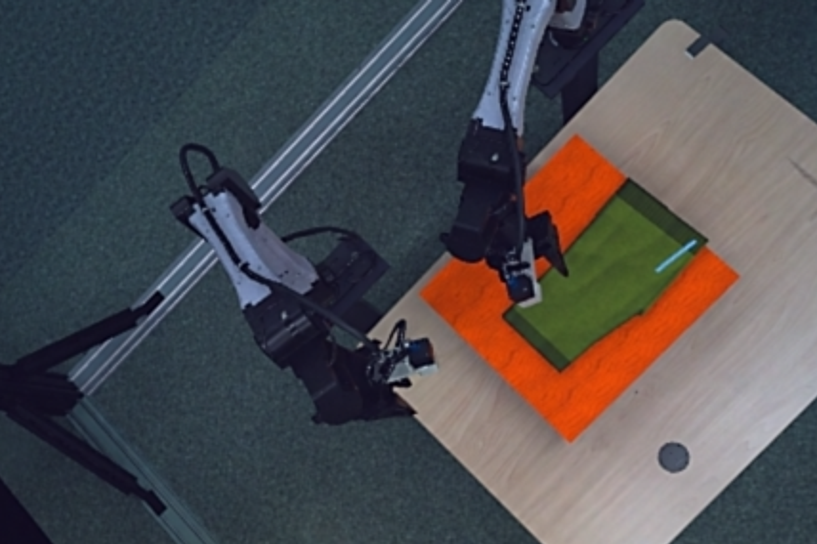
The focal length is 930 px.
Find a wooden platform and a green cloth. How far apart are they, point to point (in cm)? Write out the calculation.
Wooden platform: at (478, 310), depth: about 149.8 cm
Green cloth: at (653, 258), depth: about 143.5 cm
Difference across the image: about 27.4 cm
Depth difference = 149.8 - 143.5 = 6.3 cm
Total distance = sqrt(difference across the image^2 + depth difference^2) = sqrt(27.4^2 + 6.3^2) = 28.1 cm
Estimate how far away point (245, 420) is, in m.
2.351
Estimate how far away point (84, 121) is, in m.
2.568
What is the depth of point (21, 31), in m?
2.652
